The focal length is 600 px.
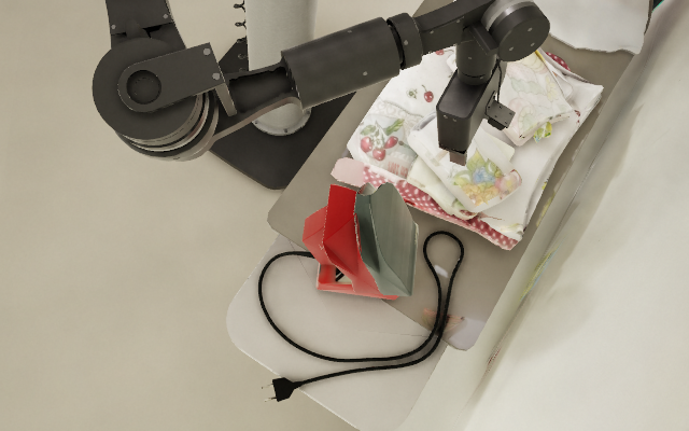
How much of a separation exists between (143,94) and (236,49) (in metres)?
1.669

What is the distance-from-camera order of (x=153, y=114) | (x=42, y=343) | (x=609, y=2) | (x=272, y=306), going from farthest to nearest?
(x=42, y=343)
(x=609, y=2)
(x=272, y=306)
(x=153, y=114)

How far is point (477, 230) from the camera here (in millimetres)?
969

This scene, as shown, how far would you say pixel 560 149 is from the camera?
1.055 meters

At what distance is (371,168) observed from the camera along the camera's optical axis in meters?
0.989

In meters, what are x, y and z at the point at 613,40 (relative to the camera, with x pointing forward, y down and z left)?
(1.179, -0.345, -0.530)

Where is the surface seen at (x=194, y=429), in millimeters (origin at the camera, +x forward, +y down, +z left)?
(1663, 595, 418)

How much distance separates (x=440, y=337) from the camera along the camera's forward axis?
0.956 meters

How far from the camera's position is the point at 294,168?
74.95 inches

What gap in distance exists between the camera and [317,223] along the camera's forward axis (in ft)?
2.529

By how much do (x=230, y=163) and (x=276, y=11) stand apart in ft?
2.086

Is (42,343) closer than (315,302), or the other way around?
(315,302)

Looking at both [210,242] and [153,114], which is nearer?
[153,114]

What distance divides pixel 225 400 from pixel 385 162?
3.330ft

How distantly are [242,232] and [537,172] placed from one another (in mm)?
1057

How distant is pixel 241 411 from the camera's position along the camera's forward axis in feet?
5.549

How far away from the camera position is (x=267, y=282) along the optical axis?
0.964 meters
